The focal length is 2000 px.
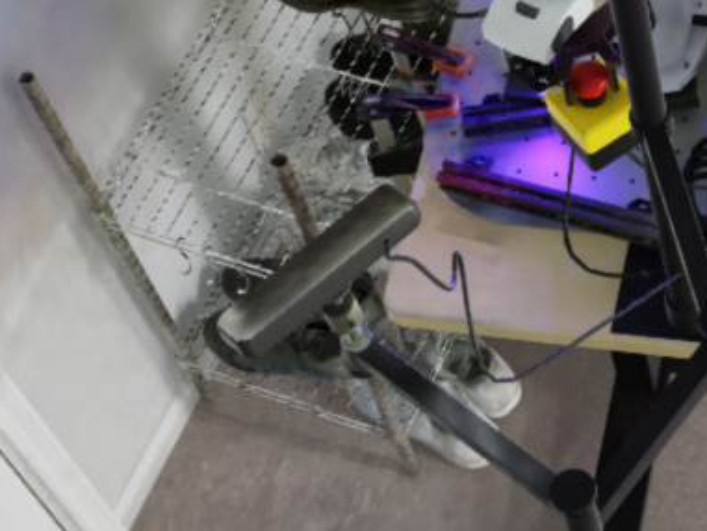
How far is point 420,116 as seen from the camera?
2.34 metres

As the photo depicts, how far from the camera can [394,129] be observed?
326.7 centimetres

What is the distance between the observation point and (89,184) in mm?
2773

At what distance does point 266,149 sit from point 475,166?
4.113 feet

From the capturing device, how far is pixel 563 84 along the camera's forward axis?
180.2 cm

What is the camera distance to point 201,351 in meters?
3.19

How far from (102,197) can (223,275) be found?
42.8 cm

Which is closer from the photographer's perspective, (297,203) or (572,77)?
(572,77)

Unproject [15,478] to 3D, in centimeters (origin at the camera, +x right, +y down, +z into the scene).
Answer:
(-49.0, 30.8, 290.7)

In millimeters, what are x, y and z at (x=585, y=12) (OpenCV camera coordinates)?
(191, -209, 1647)

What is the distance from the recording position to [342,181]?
323.3 centimetres

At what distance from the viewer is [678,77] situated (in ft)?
6.80

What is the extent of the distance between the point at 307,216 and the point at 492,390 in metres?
0.73

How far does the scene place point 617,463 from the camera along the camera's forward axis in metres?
1.49

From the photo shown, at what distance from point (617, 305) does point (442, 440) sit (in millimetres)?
1154

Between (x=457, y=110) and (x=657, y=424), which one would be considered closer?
(x=657, y=424)
